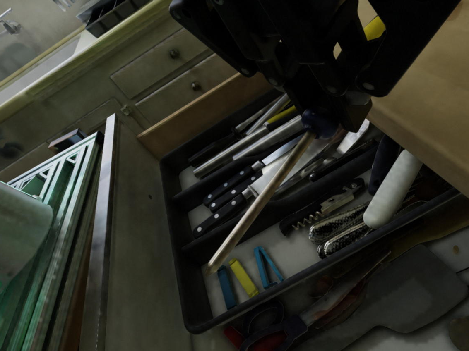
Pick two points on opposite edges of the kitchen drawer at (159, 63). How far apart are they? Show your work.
Physical span ≈ 10.1 cm
Opposite edges: (150, 49), (167, 74)
Span in pixels = √((167 - 150)² + (74 - 49)²) = 30 px
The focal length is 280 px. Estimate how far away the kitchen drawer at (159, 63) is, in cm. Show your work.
Distance = focal length × physical span / span in pixels = 280 × 10.1 / 30 = 94.3 cm
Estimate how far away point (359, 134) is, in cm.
39.5
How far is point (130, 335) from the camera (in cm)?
27.0
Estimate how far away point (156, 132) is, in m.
0.565
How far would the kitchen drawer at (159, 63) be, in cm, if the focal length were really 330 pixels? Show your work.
Distance = focal length × physical span / span in pixels = 330 × 10.1 / 30 = 111.1 cm
